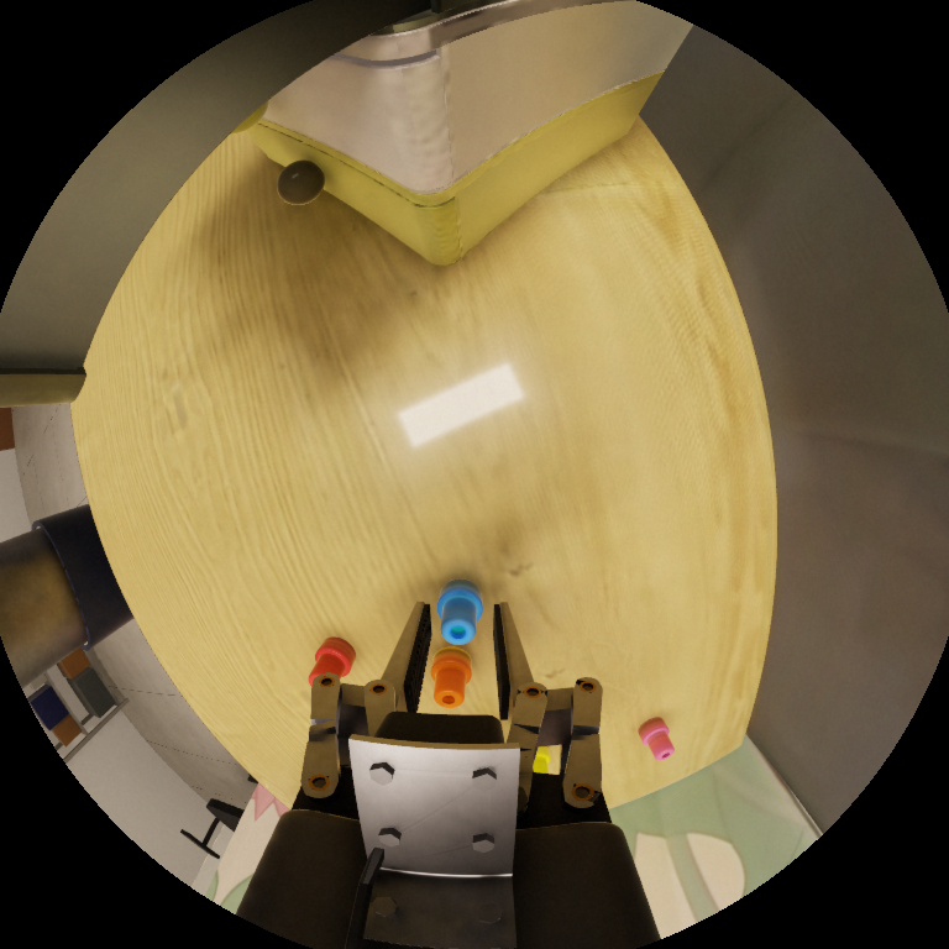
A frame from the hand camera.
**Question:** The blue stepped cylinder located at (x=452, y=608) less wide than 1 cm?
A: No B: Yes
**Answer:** A

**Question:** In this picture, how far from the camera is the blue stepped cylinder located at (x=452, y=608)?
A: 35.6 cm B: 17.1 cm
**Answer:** B

